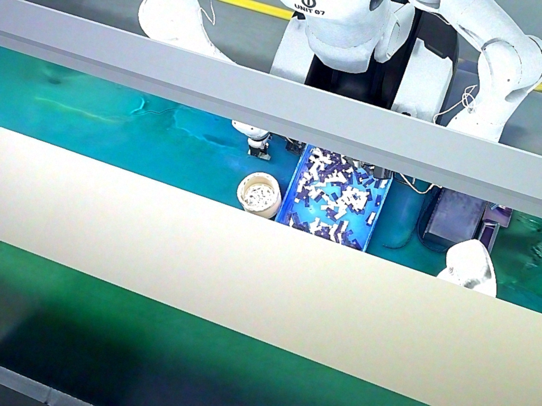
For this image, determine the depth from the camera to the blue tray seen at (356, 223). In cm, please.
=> About 196 centimetres
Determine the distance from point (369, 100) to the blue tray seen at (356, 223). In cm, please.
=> About 77 centimetres
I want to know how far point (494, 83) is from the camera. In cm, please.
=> About 147 centimetres
